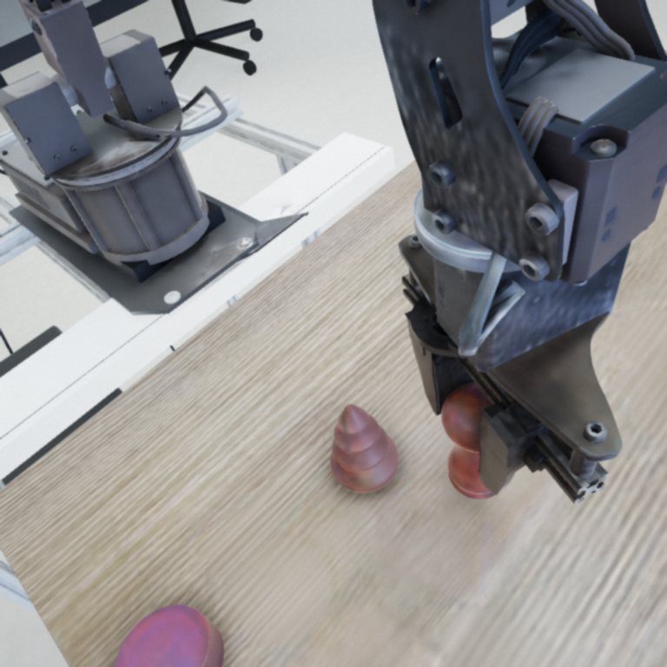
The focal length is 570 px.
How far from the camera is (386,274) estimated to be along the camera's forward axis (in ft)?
1.247

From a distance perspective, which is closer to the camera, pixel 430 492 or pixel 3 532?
pixel 430 492

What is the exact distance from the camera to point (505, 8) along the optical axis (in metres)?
0.101

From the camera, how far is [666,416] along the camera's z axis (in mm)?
277

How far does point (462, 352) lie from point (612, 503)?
0.556 ft

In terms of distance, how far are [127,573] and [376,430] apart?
0.139 metres

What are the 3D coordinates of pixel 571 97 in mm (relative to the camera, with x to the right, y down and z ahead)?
(42, -42, 102)

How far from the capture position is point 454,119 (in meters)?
0.114

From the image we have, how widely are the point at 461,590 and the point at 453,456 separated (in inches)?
2.26

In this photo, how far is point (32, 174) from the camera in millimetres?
450

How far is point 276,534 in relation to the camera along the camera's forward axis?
0.273 meters

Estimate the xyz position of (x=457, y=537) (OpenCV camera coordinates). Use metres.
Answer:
(0.056, 0.092, 0.257)

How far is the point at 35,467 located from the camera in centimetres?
32.7

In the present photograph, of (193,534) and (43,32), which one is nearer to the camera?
(193,534)

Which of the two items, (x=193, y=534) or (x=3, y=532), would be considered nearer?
(x=193, y=534)

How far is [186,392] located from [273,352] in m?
0.057

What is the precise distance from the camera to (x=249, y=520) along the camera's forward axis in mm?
281
